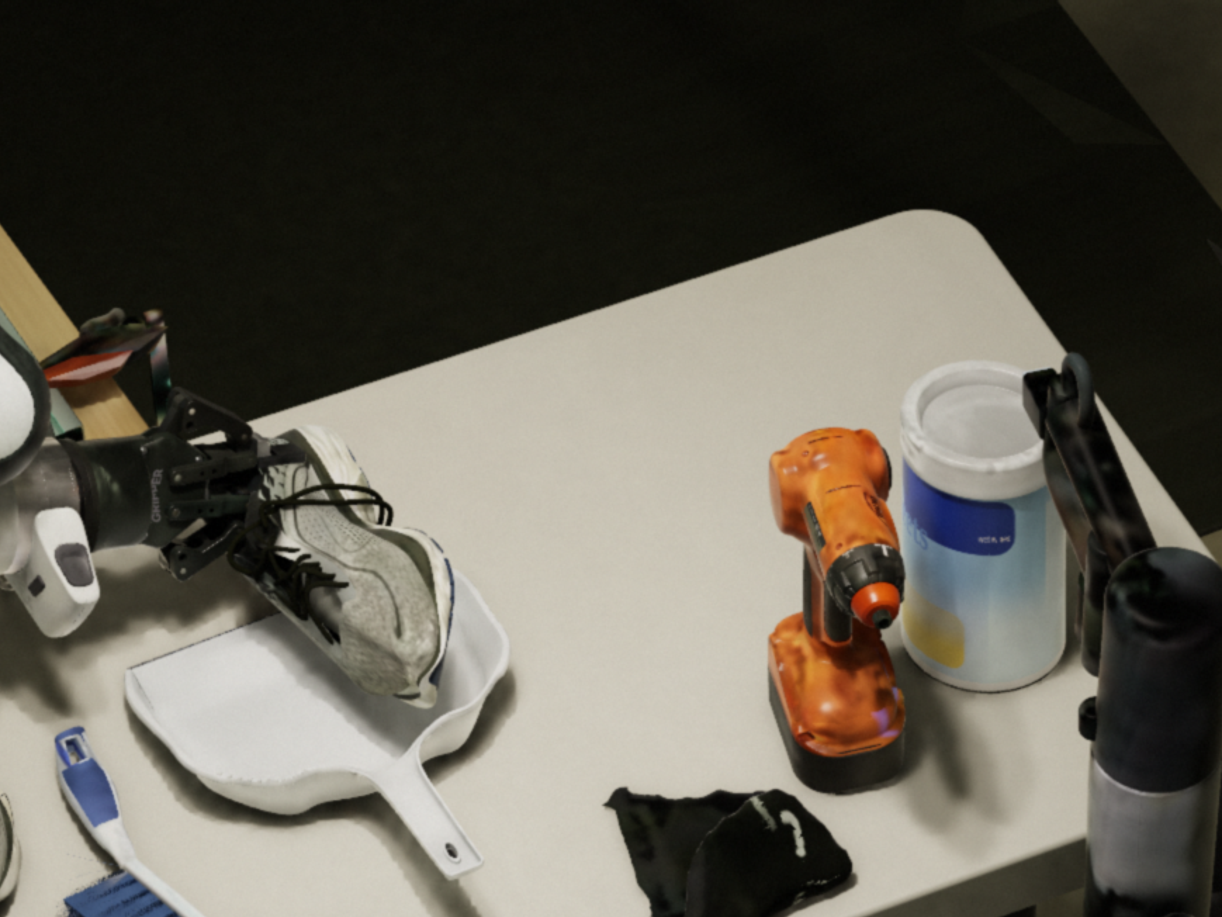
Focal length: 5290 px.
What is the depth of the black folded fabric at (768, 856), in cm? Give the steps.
Actual span: about 10.9 cm
Endpoints: (686, 903), (824, 825)
Span in the image = sqrt((824 - 686)^2 + (903 - 825)^2) = 159 px
Distance from the camera = focal length * actual span / span in the image = 5290 * 10.9 / 159 = 362.6 cm
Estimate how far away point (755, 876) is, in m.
3.443
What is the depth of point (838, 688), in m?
3.498
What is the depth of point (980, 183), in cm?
521.5
